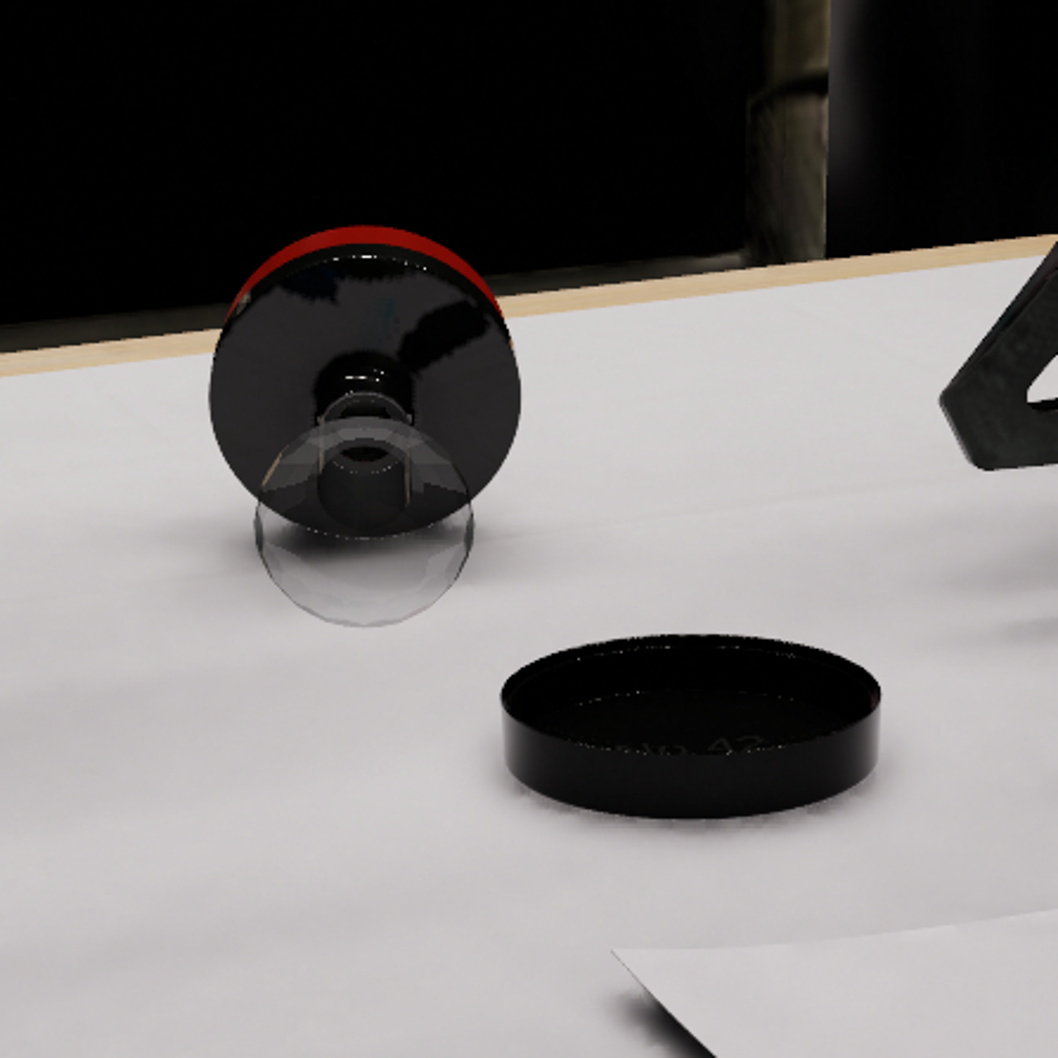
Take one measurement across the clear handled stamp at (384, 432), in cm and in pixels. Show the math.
Real size: about 5.1 cm
Opposite edges: (210, 364), (494, 476)
Size in pixels = sqrt((494 - 210)^2 + (476 - 364)^2) = 305 px
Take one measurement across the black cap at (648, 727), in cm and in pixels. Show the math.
Real size: about 5.2 cm
Opposite edges: (502, 727), (880, 727)
Size in pixels = 880 - 502 = 378 px
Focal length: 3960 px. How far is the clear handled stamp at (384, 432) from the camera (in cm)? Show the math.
Depth = focal length * real size / size in pixels = 3960 * 5.1 / 305 = 66.2 cm
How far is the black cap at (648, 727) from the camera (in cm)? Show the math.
Depth = focal length * real size / size in pixels = 3960 * 5.2 / 378 = 54.5 cm
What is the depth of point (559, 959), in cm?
49.3
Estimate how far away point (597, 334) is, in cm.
80.6
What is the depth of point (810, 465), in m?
0.706
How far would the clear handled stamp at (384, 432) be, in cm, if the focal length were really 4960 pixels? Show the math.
Depth = focal length * real size / size in pixels = 4960 * 5.1 / 305 = 82.9 cm
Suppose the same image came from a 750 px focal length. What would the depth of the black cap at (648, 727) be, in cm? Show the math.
Depth = focal length * real size / size in pixels = 750 * 5.2 / 378 = 10.3 cm
